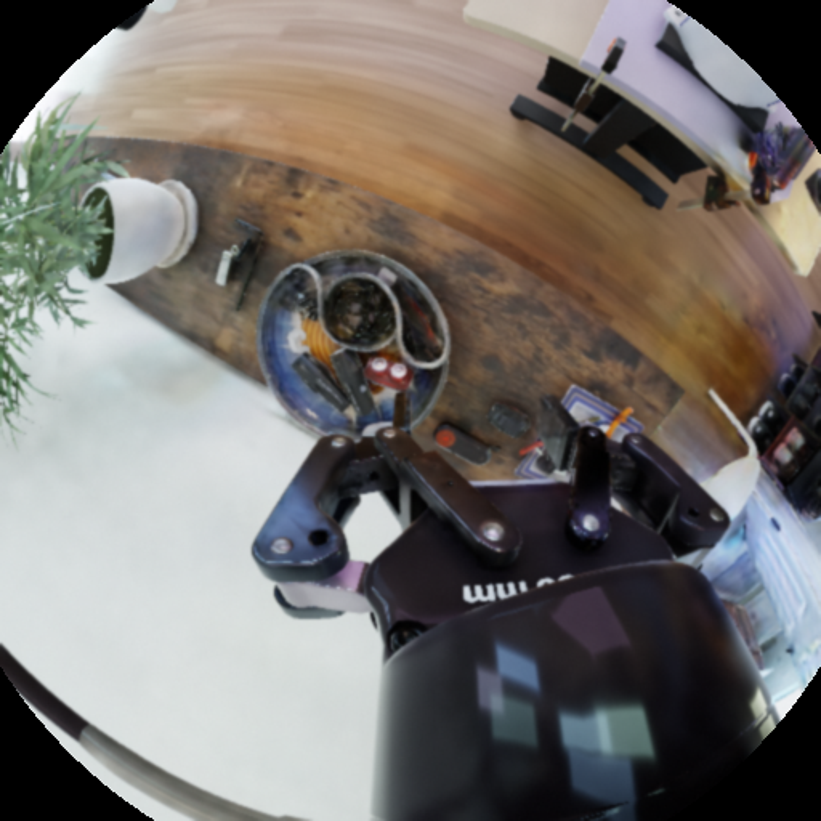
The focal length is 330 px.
In camera coordinates, the lamp near 313,377 has a depth of 45.3 centimeters.
In the wrist view, the vertical jog that puts the tool tip in line with the point at 403,225 is 11.3 centimeters up.
The end effector points straight at the point at 382,515 after shifting 7.3 centimeters left and 25.5 centimeters down.
Relative to the jaws, the side-to-side position of the rectangular tray near 581,398 is 19.5 centimeters right.
For the fingers to line up with the lamp near 313,377, the hand should shift 17.2 centimeters left.
